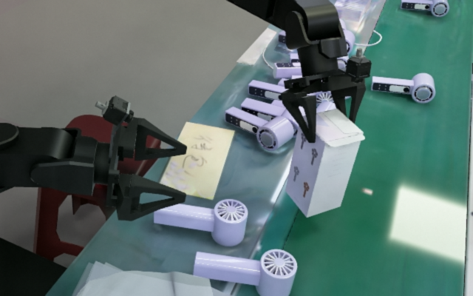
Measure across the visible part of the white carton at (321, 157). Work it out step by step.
Actual size ≈ 18.2 cm
Opposite edges: (302, 212), (339, 110)
Size in the image = sqrt((339 - 302)^2 + (212 - 110)^2) = 109 px
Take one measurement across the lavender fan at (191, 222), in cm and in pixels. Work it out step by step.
Actual size ≈ 15.7 cm
Opposite edges: (153, 222), (246, 222)
Size in the image = 246 - 153 = 93 px
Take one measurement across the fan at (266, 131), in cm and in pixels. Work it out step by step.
Actual size ≈ 13.3 cm
Opposite edges: (234, 125), (292, 136)
Size in the image = sqrt((292 - 234)^2 + (136 - 125)^2) = 59 px
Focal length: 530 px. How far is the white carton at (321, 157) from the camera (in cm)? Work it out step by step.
Depth = focal length * actual size / size in the image = 530 * 18.2 / 109 = 88.5 cm
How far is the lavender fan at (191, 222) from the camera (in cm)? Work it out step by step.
Depth = focal length * actual size / size in the image = 530 * 15.7 / 93 = 89.5 cm
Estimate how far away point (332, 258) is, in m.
0.90
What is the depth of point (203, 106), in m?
1.22
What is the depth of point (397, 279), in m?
0.88
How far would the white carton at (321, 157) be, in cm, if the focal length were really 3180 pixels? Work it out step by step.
Depth = focal length * actual size / size in the image = 3180 * 18.2 / 109 = 531.0 cm
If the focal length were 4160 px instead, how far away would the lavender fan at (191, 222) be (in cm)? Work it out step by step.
Depth = focal length * actual size / size in the image = 4160 * 15.7 / 93 = 702.3 cm
